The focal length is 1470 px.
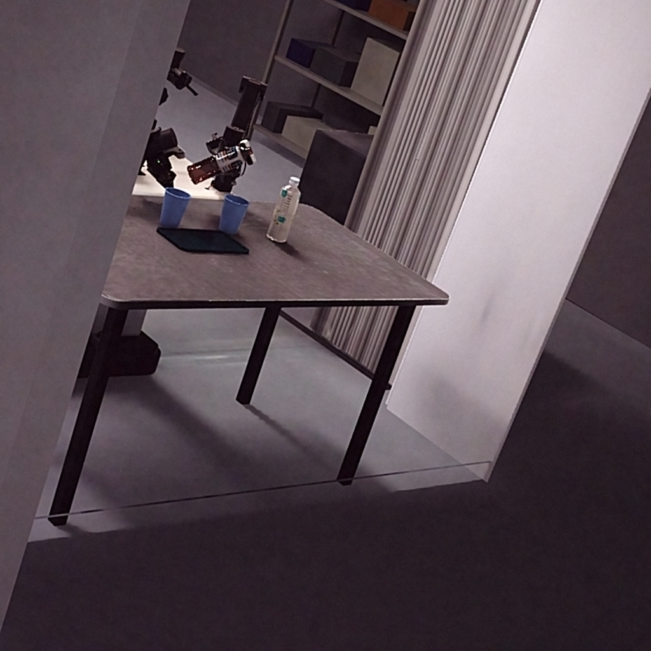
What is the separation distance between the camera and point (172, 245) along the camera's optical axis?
435.4 centimetres

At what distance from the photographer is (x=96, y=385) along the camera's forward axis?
401.1cm

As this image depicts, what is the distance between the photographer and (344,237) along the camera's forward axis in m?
5.01

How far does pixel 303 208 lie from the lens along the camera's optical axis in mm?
5183

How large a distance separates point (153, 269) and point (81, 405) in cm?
42.7

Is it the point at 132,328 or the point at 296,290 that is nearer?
the point at 296,290

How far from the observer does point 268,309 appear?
5.23m

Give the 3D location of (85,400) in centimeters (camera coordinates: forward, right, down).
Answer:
(404.1, -65.9, 20.7)

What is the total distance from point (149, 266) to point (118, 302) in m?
0.34

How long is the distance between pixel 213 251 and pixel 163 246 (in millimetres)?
170

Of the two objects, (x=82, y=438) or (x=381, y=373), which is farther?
(x=381, y=373)

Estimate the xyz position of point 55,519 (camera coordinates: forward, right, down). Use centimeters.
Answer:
(415.3, -76.2, 54.8)

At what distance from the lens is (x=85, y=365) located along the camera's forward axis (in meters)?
5.01

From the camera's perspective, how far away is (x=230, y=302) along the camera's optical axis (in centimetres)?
407.8

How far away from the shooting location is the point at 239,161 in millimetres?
4516

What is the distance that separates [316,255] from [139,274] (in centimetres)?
83.8

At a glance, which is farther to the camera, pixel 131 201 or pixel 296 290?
pixel 131 201

